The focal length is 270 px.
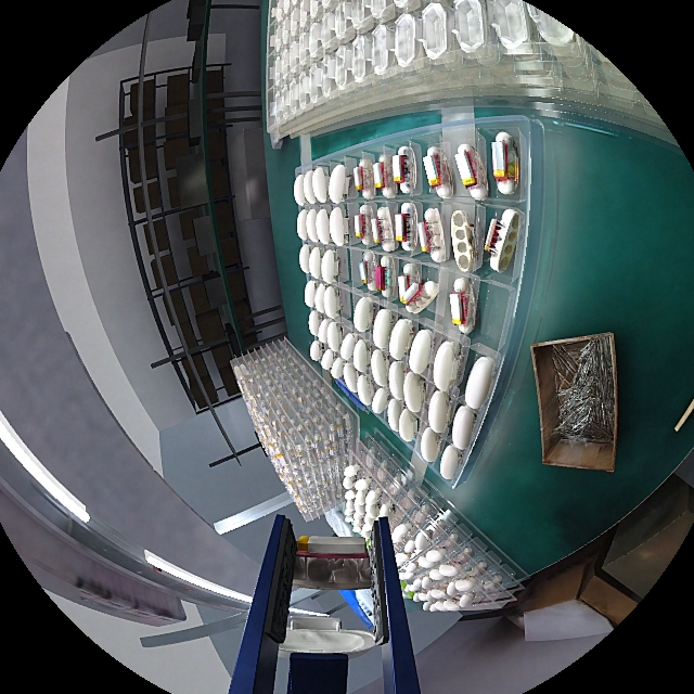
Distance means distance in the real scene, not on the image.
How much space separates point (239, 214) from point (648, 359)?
1997 mm

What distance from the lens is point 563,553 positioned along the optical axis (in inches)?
8.18

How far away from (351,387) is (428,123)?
1.458 ft

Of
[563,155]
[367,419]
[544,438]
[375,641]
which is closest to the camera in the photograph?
[375,641]

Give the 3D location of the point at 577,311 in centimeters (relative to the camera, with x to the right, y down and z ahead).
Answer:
(19.9, -3.0, 17.0)

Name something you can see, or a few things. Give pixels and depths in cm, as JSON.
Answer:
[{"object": "finished case", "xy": [420, 346], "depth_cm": 30.5}]

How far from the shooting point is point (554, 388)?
0.664ft

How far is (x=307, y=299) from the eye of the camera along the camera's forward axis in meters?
0.542

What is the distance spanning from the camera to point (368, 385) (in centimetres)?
46.7

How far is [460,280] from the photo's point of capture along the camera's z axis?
254mm

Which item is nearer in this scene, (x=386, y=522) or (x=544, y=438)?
(x=386, y=522)

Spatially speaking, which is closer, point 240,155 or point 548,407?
point 548,407

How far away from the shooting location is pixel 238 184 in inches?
55.97

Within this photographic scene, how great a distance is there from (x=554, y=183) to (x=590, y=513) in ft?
1.151

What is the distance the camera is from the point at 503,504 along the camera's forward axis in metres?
0.302

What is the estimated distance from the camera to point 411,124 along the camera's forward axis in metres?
0.230

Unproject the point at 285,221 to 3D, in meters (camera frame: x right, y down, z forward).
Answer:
(-0.154, -0.314, 0.611)
